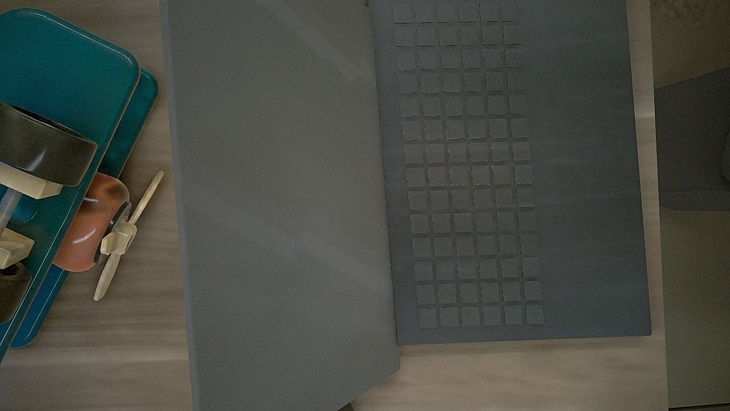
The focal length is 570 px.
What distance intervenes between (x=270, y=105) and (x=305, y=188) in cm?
6.0

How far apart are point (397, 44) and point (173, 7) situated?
0.202 metres

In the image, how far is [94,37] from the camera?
15.14 inches

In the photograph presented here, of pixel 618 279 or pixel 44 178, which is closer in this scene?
pixel 44 178

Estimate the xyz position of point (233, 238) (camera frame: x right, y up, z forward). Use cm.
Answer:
(-7.7, -1.9, 33.3)

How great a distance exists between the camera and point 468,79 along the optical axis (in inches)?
18.32

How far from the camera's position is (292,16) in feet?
1.270

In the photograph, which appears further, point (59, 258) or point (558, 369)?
point (558, 369)

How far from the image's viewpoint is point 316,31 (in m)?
0.406

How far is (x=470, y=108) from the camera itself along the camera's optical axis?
0.465 metres

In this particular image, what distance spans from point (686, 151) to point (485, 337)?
0.956 m

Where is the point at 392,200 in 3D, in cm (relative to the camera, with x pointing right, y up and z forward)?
(2.2, 0.4, 46.2)

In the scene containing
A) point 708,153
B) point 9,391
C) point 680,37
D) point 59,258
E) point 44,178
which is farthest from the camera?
point 680,37

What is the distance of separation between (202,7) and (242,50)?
0.112 ft

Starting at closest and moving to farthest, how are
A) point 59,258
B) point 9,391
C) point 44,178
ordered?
1. point 44,178
2. point 59,258
3. point 9,391

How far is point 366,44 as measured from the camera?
456 mm

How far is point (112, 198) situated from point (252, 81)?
144 millimetres

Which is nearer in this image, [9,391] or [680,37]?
[9,391]

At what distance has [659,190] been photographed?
48.79 inches

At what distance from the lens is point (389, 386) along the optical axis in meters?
0.478

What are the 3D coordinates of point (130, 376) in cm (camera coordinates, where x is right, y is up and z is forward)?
(-19.2, -14.0, 46.7)

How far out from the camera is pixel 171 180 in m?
0.472

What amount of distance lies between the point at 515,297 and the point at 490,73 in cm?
18.4
